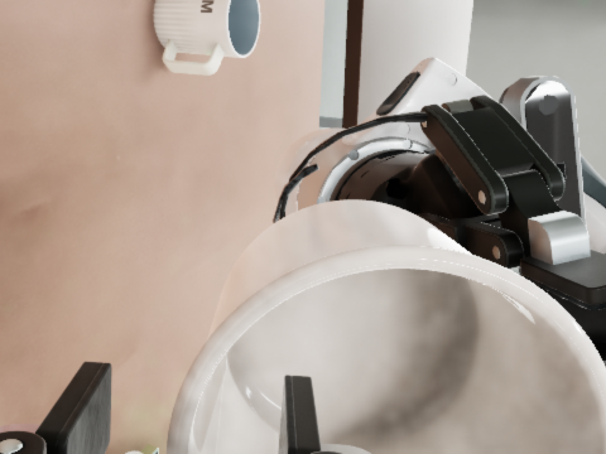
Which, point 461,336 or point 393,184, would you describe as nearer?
point 461,336

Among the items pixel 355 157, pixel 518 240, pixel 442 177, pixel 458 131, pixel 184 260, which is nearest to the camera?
pixel 518 240

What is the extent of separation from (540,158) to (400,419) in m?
0.101

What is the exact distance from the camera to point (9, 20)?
0.532 metres

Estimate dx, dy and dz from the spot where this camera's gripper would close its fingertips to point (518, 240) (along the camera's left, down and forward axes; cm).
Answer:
(-9.7, -4.0, 5.7)

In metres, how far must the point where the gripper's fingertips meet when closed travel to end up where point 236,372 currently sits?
0.055

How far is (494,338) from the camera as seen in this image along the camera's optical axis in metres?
0.200

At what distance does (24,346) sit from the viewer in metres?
0.607

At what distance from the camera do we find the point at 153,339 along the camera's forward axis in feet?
2.682

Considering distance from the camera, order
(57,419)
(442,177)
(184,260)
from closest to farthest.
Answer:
(57,419), (442,177), (184,260)

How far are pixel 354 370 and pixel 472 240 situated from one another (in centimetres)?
6.4

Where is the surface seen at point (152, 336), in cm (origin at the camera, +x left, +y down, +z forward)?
(18.8, 13.6, 81.3)

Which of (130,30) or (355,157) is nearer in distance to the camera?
(355,157)

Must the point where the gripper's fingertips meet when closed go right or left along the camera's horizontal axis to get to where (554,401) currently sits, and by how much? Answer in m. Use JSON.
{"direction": "right", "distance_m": 0.086}

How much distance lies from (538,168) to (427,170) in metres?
0.056

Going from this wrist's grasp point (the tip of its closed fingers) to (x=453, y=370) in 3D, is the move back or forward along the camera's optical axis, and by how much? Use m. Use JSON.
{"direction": "forward", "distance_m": 0.060}

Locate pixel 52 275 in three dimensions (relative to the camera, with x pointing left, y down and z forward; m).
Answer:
(0.243, 0.047, 0.627)

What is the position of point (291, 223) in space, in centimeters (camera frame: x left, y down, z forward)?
(0.4, -0.1, 19.2)

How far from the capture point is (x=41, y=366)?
0.632 metres

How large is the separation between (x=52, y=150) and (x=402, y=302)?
47.6 centimetres

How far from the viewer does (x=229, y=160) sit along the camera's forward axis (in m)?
0.931

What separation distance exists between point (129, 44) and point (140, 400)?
0.428 metres

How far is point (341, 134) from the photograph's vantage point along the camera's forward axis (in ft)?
0.824

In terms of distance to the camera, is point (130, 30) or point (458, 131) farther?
point (130, 30)

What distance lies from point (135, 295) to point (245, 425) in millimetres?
591

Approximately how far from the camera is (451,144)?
241mm

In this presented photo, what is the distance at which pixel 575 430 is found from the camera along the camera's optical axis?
5.89 inches
